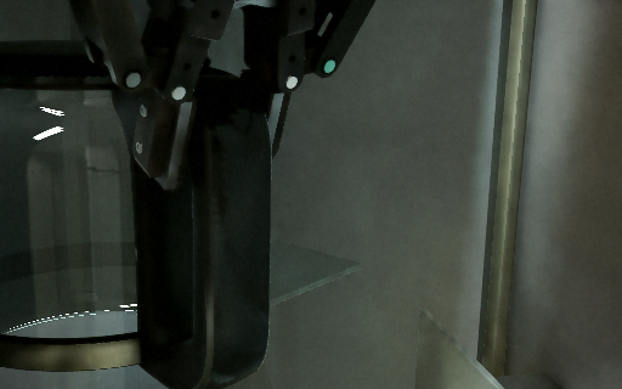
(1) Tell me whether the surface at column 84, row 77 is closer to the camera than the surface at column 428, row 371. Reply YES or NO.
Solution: YES
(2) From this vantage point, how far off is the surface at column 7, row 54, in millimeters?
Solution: around 358 millimeters
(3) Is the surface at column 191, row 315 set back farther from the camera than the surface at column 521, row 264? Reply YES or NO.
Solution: NO
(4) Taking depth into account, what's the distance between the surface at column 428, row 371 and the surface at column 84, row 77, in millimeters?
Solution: around 249 millimeters
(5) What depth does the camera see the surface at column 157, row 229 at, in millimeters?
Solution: around 365 millimeters
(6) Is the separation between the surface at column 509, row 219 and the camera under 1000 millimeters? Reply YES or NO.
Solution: YES
